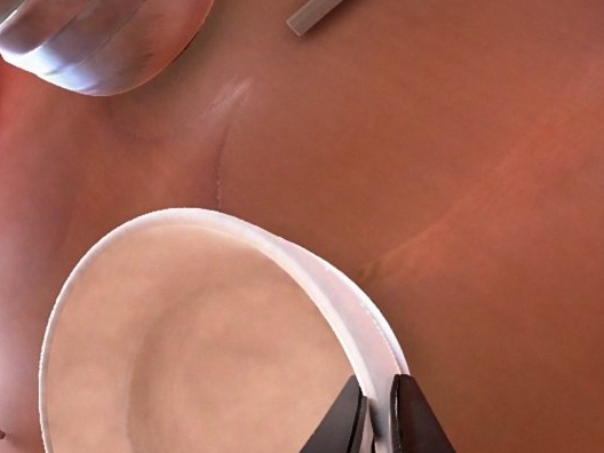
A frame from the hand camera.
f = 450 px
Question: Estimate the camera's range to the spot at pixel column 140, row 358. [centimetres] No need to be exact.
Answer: 15

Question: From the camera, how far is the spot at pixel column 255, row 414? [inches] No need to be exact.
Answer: 5

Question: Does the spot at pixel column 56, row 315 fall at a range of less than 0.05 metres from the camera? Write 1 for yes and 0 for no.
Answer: 0

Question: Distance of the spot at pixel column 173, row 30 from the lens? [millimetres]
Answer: 192

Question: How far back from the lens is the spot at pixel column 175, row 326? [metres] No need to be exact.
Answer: 0.15

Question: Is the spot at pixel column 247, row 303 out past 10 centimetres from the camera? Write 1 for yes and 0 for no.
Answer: 1

